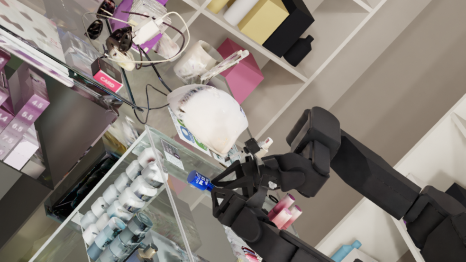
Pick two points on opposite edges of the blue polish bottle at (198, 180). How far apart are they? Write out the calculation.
Actual span ~ 5.1 cm
Opposite edges: (188, 174), (208, 186)
Span in pixels = sqrt((208 - 188)**2 + (186 - 174)**2) = 23 px
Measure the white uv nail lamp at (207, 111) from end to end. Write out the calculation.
Actual span ~ 19.1 cm
Opposite edges: (179, 87), (237, 138)
Span in pixels = sqrt((237 - 179)**2 + (138 - 87)**2) = 77 px
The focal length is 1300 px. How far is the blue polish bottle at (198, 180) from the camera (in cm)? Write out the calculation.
Depth = focal length * actual span / span in pixels = 1300 * 5.1 / 23 = 288.3 cm
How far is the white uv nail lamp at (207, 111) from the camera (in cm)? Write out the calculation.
Depth = focal length * actual span / span in pixels = 1300 * 19.1 / 77 = 322.5 cm
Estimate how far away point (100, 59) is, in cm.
300.9
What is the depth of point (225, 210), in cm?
267.9
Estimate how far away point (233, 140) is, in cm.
315.9
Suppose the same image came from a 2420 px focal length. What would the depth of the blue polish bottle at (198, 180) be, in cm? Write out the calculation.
Depth = focal length * actual span / span in pixels = 2420 * 5.1 / 23 = 536.6 cm
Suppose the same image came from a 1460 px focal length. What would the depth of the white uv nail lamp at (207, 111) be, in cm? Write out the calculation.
Depth = focal length * actual span / span in pixels = 1460 * 19.1 / 77 = 362.2 cm
